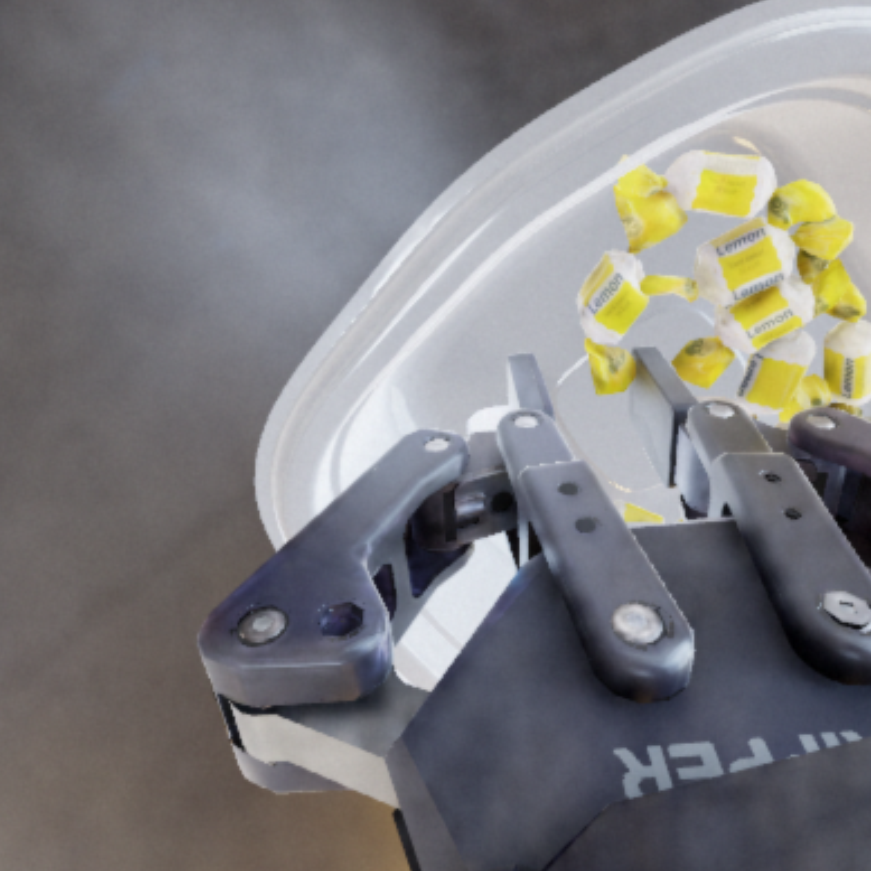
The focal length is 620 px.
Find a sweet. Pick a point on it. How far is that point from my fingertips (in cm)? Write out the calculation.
Where the fingertips would meet: at (584, 382), depth ≈ 17.1 cm
Sweet: at (648, 220), depth ≈ 14.7 cm
Ahead = object depth − fingertip depth = 14.7 − 17.1 = -2.4 cm
Right of the fingertips ≈ 1.3 cm
Down from the fingertips ≈ -3.8 cm
Straight-line distance = √(ahead² + right² + down²) = √((-2.4)² + 1.3² + (-3.8)²) = 4.7 cm
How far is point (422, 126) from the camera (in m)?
0.148
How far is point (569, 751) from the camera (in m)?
0.064
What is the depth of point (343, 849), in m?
0.274
